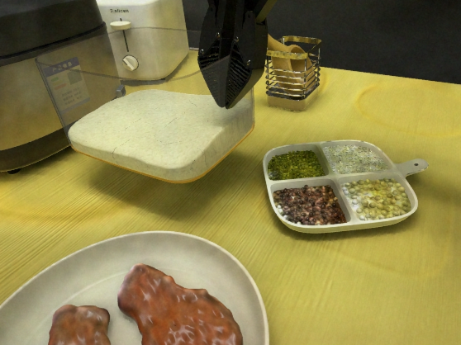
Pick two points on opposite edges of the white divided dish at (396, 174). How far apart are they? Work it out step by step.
True size ≈ 16.4 cm
Opposite edges: (267, 191), (406, 180)
Size in the image = √((406 − 267)² + (191 − 180)²) = 139 px
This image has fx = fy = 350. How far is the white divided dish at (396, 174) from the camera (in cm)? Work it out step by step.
Depth = focal length × true size / size in the image = 350 × 16.4 / 139 = 41.3 cm
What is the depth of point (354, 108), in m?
0.621
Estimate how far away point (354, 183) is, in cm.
41.6
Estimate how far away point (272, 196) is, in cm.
40.1
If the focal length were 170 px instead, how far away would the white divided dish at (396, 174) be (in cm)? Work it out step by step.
Depth = focal length × true size / size in the image = 170 × 16.4 / 139 = 20.1 cm
